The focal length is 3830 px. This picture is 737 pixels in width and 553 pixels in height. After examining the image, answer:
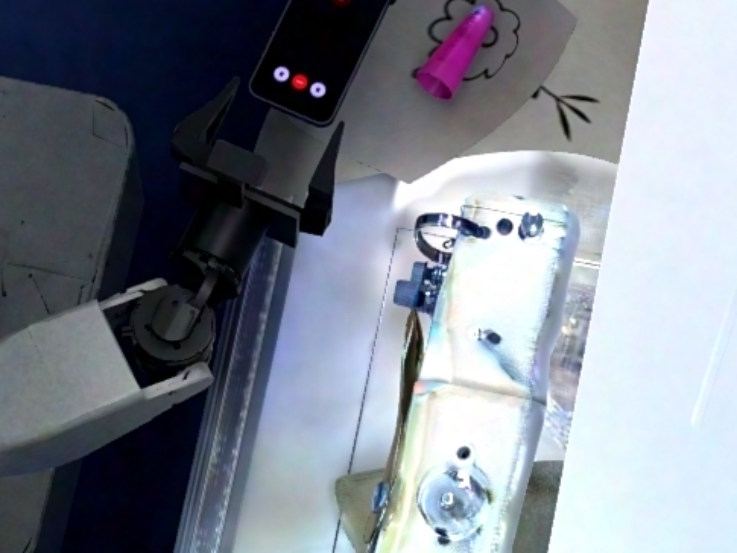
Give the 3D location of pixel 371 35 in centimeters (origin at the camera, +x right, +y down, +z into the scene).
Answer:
(0.2, -19.4, 307.9)

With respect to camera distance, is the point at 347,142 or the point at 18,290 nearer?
the point at 347,142

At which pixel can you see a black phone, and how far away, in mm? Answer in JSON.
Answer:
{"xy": [321, 50], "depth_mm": 3074}

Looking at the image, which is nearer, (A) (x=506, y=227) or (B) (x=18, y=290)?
(A) (x=506, y=227)

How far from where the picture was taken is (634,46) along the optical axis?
3.26 meters

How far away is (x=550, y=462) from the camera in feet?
10.33

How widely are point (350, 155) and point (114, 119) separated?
23.41 inches

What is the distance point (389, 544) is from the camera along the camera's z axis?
289.6cm

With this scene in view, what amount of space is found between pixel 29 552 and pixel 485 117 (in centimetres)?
70.0

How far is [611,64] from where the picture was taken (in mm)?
3257

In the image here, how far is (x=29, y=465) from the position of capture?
117.01 inches

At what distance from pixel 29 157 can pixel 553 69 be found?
705 mm

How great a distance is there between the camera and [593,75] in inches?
128.10

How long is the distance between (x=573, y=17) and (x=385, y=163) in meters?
0.21

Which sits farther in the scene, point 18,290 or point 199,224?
point 18,290

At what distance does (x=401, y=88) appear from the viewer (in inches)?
127.87

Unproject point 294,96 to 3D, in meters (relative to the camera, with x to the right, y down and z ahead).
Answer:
(-0.059, -0.144, 3.063)

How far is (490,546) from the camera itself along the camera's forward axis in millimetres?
2888
